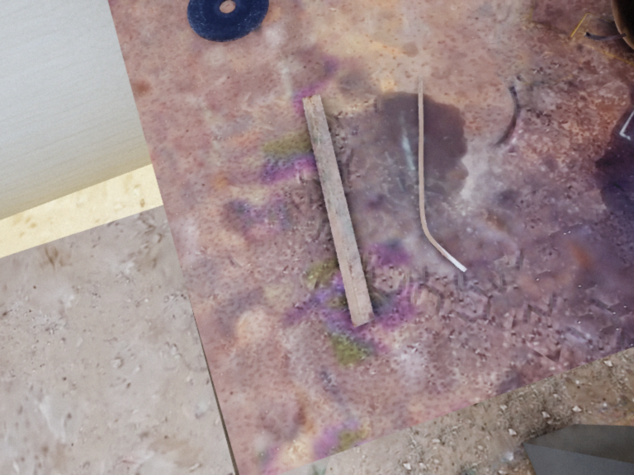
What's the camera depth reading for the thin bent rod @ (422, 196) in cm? 59.4
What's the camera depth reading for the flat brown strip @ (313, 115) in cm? 63.5
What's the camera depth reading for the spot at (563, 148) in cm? 59.5
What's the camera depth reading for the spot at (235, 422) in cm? 54.8
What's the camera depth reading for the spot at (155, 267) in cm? 152.9
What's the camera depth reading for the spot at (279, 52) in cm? 68.5
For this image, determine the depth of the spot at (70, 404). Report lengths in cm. 143.5
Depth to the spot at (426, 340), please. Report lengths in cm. 54.9
